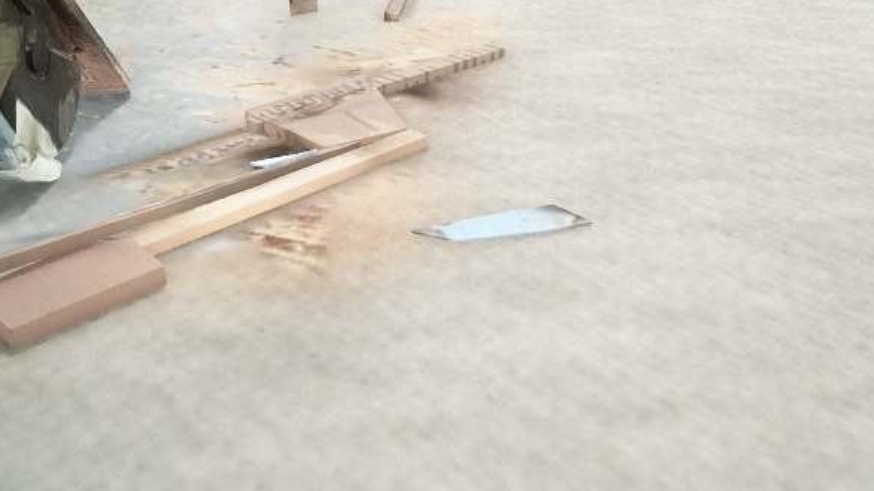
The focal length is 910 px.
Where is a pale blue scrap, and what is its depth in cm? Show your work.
Location: (520, 227)
Edge pixels: (429, 237), (576, 213)
Apparent span = √((576 - 429)² + (237 - 213)²) = 149 px
Real span ≈ 11.8 cm
Distance from the camera = focal length × real span / apparent span = 910 × 11.8 / 149 = 72.1 cm
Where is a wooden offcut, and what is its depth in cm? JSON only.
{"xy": [89, 233], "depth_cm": 61.9}
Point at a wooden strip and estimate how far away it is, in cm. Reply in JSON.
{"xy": [425, 70], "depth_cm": 96.0}
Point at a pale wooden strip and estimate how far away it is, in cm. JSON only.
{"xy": [209, 221], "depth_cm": 66.6}
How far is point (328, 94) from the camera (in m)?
0.882
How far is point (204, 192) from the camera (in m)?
0.682
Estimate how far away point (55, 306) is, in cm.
55.7
